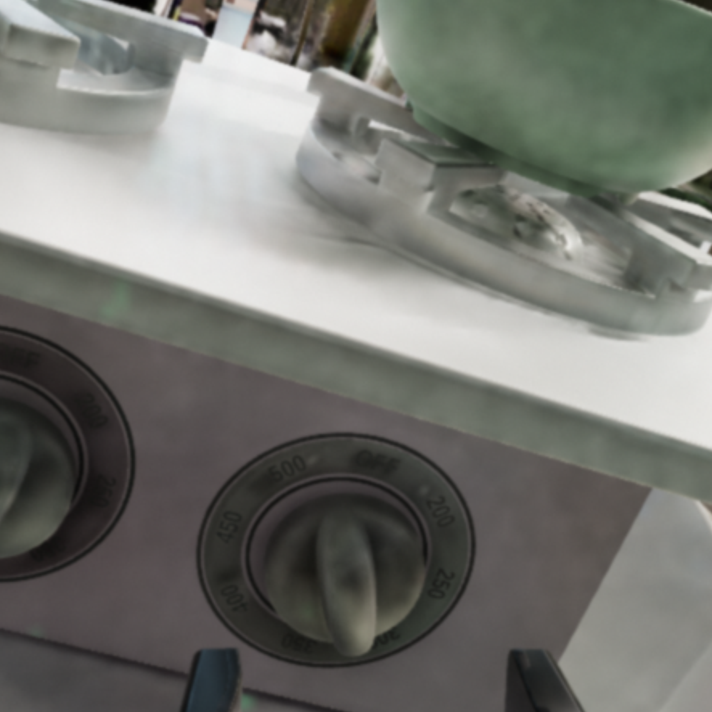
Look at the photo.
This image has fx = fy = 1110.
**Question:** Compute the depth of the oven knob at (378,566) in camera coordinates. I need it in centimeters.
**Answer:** About 22.8 cm.

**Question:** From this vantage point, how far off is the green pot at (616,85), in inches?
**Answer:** About 10.4 in.

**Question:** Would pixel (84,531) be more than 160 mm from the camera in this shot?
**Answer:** Yes.

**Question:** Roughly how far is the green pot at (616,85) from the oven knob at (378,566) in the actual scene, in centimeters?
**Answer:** About 12.8 cm.

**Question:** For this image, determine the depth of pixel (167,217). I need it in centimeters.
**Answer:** About 23.6 cm.

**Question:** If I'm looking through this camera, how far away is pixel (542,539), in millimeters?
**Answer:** About 241 mm.

